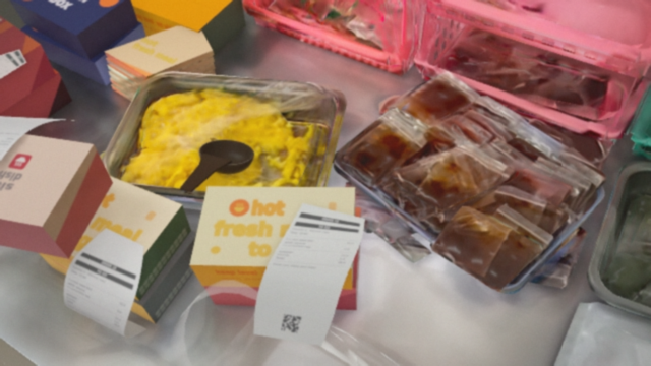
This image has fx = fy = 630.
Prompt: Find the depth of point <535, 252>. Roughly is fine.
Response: approx. 71 centimeters

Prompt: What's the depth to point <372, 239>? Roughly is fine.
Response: approx. 81 centimeters

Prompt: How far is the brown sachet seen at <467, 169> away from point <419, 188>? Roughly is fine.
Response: approx. 7 centimeters

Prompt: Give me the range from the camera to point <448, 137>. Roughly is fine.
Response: approx. 83 centimeters

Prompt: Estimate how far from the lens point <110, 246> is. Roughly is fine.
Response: approx. 70 centimeters

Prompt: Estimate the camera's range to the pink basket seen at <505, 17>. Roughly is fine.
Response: approx. 78 centimeters

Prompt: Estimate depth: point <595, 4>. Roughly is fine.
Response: approx. 76 centimeters

